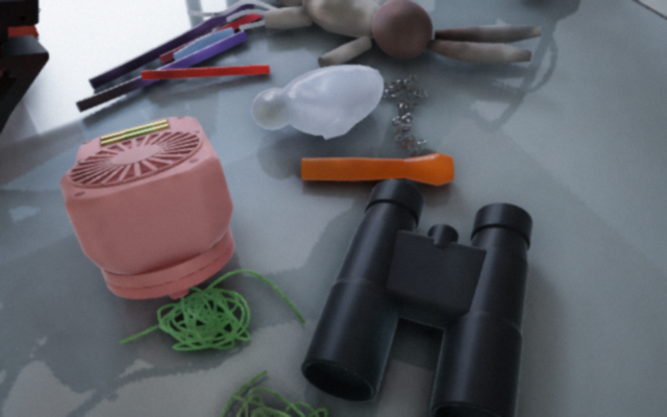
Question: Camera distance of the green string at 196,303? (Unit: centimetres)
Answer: In camera coordinates, the green string at 196,303 has a depth of 34.5cm.

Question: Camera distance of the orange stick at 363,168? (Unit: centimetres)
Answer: In camera coordinates, the orange stick at 363,168 has a depth of 40.0cm.

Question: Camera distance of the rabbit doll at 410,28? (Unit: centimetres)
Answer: In camera coordinates, the rabbit doll at 410,28 has a depth of 45.7cm.

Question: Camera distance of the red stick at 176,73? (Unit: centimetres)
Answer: In camera coordinates, the red stick at 176,73 has a depth of 46.1cm.

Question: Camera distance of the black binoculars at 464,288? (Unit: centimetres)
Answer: In camera coordinates, the black binoculars at 464,288 has a depth of 32.3cm.

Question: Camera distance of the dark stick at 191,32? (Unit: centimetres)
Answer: In camera coordinates, the dark stick at 191,32 has a depth of 49.5cm.

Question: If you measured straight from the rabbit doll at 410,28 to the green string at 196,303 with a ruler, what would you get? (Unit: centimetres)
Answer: A string stretched from the rabbit doll at 410,28 to the green string at 196,303 would measure 24.3cm.

